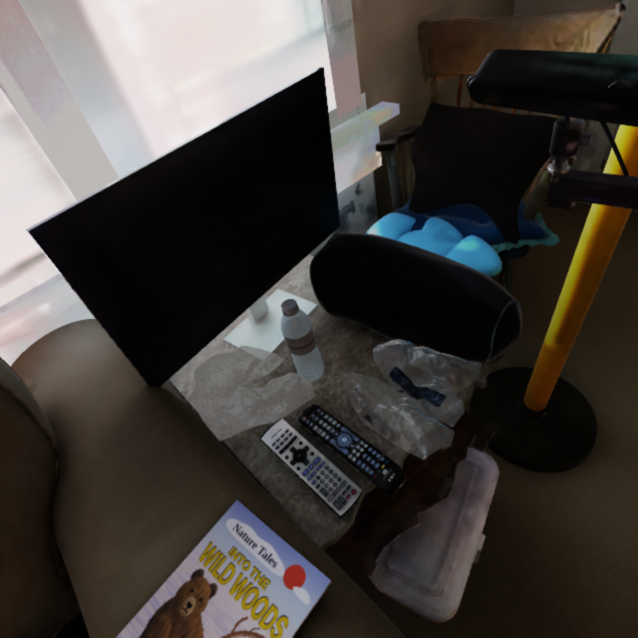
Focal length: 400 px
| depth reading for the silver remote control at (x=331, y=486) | 63.3 centimetres |
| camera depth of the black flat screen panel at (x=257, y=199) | 74.2 centimetres |
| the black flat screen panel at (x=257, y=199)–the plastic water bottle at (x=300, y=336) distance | 26.6 centimetres |
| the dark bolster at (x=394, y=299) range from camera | 75.7 centimetres |
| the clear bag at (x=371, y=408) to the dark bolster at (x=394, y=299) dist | 20.6 centimetres |
